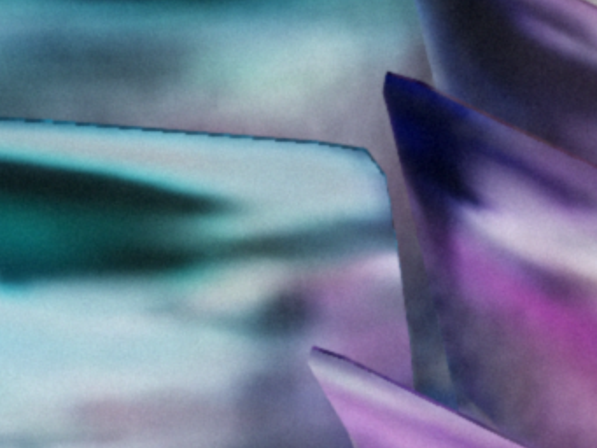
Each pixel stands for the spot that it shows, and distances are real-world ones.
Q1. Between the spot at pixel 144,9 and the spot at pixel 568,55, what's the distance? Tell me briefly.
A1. 51 mm

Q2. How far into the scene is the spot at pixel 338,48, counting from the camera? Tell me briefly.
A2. Somewhere near 518 mm.

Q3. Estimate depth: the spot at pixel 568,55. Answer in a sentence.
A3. The camera is 490 mm from the spot at pixel 568,55.

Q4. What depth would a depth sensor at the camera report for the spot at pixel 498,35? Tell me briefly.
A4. About 495 mm.

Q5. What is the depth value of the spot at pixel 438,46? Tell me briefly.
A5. Looks like 509 mm.

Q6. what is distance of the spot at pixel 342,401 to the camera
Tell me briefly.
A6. Somewhere near 480 mm.

